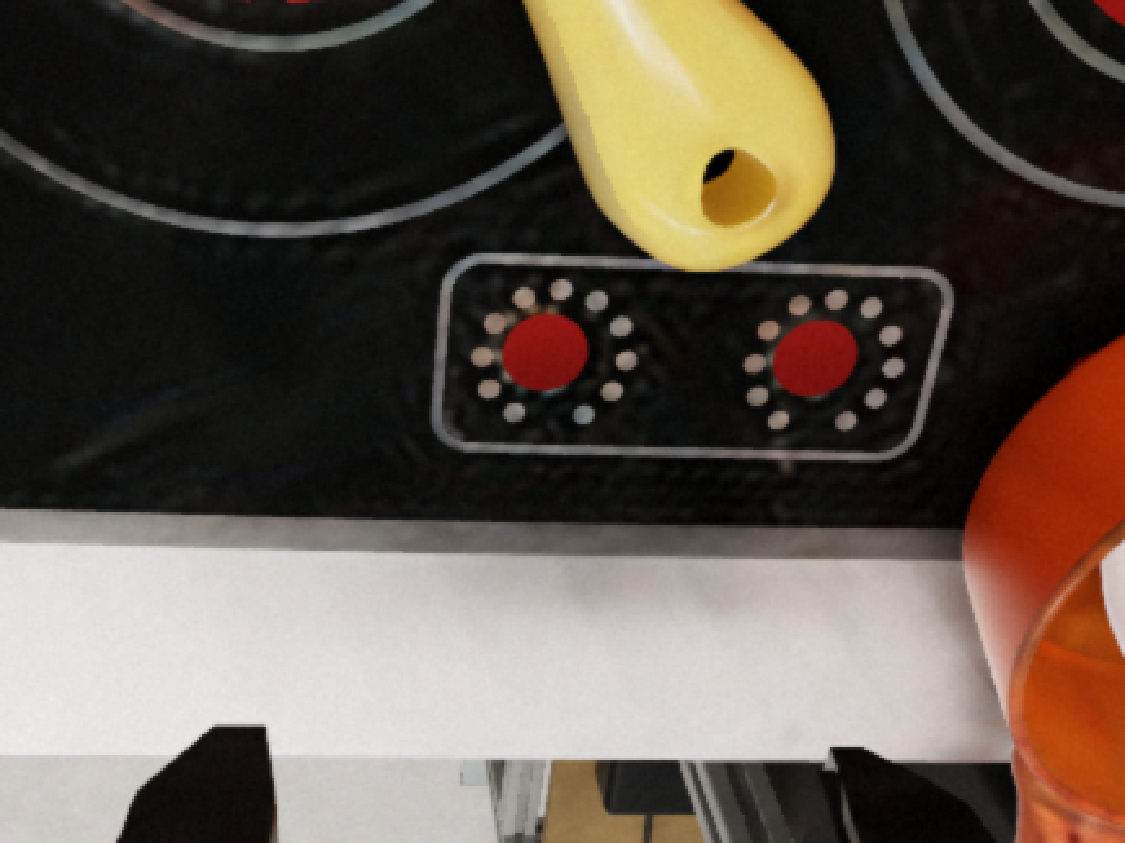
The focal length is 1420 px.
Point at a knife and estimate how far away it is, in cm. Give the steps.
Position in the image: (645, 53)
Edges: (560, 108), (772, 31)
Span in pixels = √((772 - 560)² + (108 - 31)²) = 226 px
Actual span ≈ 2.5 cm
Distance = focal length · actual span / span in pixels = 1420 · 2.5 / 226 = 15.7 cm
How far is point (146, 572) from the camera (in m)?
0.208
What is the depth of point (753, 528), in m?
0.202
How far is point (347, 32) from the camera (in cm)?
16.7
